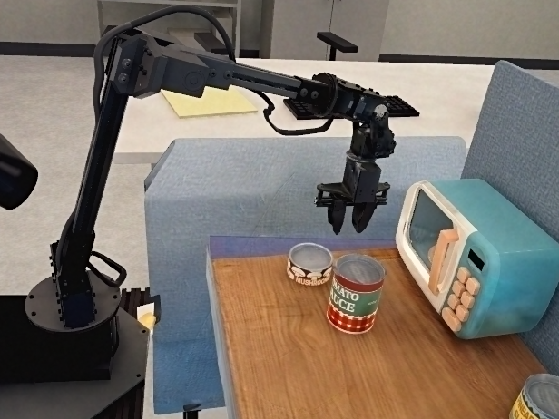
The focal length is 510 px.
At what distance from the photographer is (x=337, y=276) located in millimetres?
640

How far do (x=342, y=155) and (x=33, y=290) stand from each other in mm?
546

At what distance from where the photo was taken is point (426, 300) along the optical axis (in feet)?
2.40

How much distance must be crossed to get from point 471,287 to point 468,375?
0.358 ft

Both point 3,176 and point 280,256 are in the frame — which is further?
point 280,256

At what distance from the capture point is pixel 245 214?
85.2 centimetres

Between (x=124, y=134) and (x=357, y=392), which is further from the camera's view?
(x=124, y=134)

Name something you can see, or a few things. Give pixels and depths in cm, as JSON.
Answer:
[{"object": "tomato sauce can", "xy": [347, 317], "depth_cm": 65.1}, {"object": "teal toy microwave", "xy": [505, 257], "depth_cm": 58.8}]

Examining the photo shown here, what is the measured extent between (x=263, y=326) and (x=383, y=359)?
0.16m

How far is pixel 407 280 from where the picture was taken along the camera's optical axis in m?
0.77

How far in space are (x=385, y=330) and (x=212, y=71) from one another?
404 millimetres

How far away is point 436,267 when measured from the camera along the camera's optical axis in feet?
2.22

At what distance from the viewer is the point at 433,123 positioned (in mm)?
1377

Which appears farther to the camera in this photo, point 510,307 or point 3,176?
point 510,307

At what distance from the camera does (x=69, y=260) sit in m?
0.53

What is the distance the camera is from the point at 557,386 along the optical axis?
0.55 metres

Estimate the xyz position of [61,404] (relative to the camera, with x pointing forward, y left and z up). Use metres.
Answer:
(0.549, 0.237, -0.212)

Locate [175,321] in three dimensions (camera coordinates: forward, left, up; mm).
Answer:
(924, 189, -204)
